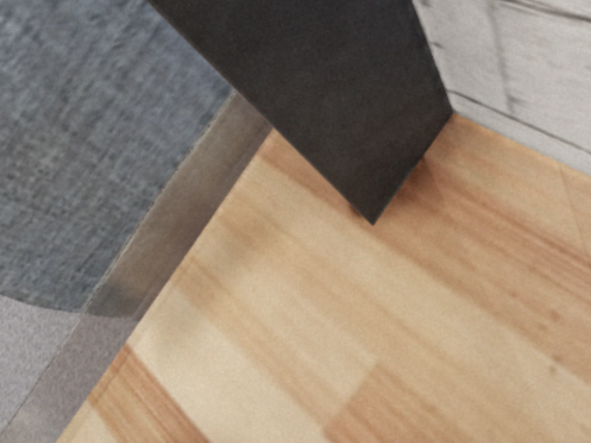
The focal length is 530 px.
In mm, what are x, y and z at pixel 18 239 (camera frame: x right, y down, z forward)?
(-96, 7, 184)

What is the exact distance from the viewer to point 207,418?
0.183 m

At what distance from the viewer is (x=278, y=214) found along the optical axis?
197 millimetres

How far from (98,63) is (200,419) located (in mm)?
125

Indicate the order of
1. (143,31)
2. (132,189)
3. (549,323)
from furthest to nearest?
1. (132,189)
2. (143,31)
3. (549,323)

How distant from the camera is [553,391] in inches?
5.39

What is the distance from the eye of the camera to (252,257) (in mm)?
196

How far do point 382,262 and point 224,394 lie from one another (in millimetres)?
73

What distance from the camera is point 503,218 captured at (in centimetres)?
15.9

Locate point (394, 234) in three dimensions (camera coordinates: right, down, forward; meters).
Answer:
(0.033, 0.005, 0.173)

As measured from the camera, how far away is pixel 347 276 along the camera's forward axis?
0.176 meters

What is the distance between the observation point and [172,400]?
0.630 feet

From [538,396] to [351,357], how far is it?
0.183ft

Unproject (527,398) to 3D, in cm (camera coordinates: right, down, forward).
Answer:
(6.4, 4.9, 13.9)

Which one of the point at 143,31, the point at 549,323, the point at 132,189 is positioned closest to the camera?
the point at 549,323

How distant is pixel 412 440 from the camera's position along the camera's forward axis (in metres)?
0.149

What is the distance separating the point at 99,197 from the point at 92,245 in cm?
2.1

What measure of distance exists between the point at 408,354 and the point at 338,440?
0.035 m

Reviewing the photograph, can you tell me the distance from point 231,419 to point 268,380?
0.020 meters

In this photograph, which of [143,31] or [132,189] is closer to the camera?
[143,31]

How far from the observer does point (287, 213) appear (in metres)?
0.196
